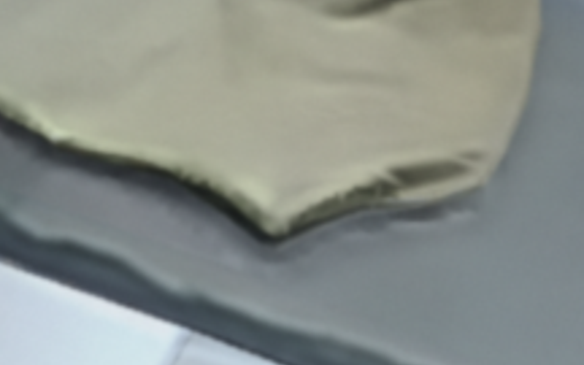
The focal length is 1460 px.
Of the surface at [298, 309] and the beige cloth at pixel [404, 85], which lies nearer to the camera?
The surface at [298, 309].
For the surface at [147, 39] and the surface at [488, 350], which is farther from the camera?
The surface at [147, 39].
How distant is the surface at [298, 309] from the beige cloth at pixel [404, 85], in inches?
7.8 in.
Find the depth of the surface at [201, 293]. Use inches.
27.4 in.
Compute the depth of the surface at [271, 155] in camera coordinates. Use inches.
29.7 in.
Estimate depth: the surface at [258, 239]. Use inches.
28.6 in.
